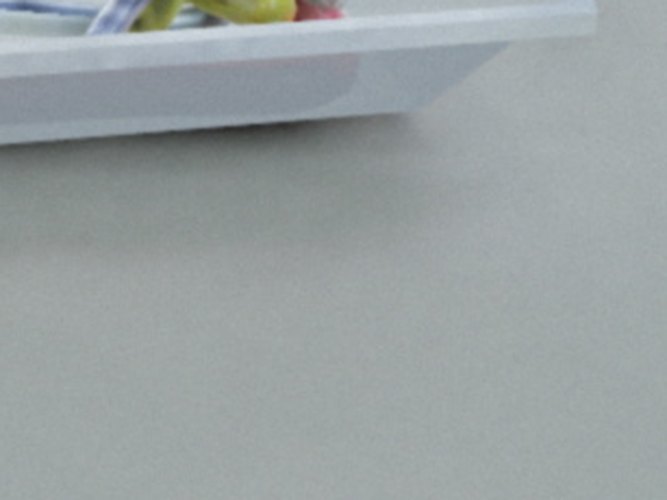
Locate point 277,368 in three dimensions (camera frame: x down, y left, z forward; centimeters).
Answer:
(1.1, 0.5, 21.8)

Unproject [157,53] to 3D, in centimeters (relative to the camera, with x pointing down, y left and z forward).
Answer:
(-1.9, 1.7, 22.3)

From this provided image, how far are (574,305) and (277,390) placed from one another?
3.4 centimetres

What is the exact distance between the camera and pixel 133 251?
23.3cm

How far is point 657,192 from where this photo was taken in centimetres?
25.3

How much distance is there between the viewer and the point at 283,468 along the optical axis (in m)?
0.206

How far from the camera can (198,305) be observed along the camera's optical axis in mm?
226

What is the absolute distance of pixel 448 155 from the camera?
256 millimetres

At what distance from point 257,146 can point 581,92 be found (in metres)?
0.041

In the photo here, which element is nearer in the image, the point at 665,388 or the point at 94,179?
the point at 665,388

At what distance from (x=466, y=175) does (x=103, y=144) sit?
0.128ft

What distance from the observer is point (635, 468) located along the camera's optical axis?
0.692 ft

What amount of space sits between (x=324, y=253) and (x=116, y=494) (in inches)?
1.78

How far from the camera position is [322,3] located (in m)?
0.263

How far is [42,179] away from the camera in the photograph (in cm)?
24.3

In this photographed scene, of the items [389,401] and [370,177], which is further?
[370,177]

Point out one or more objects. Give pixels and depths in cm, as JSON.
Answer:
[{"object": "thin rod", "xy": [24, 16], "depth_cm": 26.2}]

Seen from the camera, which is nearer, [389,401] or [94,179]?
[389,401]
